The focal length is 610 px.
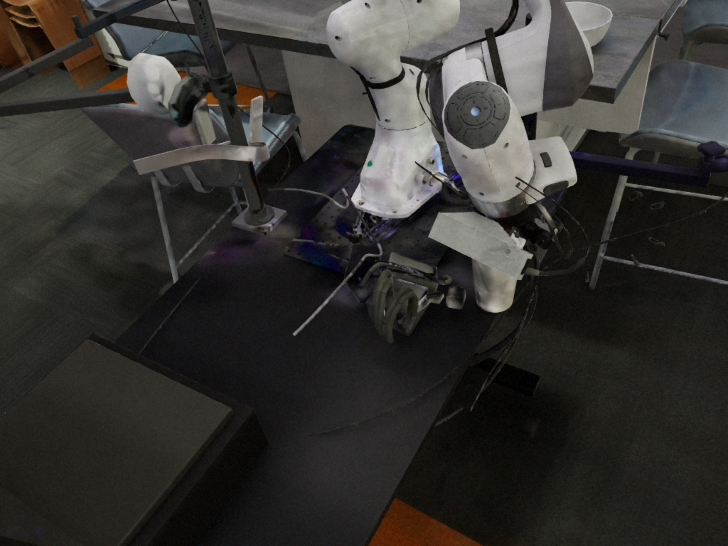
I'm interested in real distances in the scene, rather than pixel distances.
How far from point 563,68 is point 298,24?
4.422 ft

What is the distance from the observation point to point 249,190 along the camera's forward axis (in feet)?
4.156

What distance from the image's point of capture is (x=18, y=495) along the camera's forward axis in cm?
79.7

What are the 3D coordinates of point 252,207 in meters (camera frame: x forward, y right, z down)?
(1.296, -0.235, -0.138)

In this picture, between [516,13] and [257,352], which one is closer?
[516,13]

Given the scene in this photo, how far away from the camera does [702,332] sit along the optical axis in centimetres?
202.2

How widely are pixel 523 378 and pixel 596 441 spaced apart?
11.19 inches

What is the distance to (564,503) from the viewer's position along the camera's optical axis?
1.674m

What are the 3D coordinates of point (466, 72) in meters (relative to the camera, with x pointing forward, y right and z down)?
(0.675, 0.113, -0.221)

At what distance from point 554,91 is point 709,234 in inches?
78.81

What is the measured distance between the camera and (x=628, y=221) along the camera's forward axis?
245.6 cm

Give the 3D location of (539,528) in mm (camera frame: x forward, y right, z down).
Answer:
(1635, 468, 683)

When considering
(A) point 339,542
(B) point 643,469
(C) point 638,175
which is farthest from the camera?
(B) point 643,469

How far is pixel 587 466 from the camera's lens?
1.741m

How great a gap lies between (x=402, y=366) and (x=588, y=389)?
44.77 inches

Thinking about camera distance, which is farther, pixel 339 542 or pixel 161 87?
pixel 161 87

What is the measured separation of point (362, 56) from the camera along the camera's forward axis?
42.08 inches

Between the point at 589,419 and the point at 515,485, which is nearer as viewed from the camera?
the point at 515,485

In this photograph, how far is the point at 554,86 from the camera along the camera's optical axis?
67.4cm

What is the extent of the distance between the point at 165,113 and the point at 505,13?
3.432 ft

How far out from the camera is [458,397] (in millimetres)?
1128

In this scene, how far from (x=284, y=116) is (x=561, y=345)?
125.2cm

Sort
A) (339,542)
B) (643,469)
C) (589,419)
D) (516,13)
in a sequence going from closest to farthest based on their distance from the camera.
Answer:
(516,13), (339,542), (643,469), (589,419)
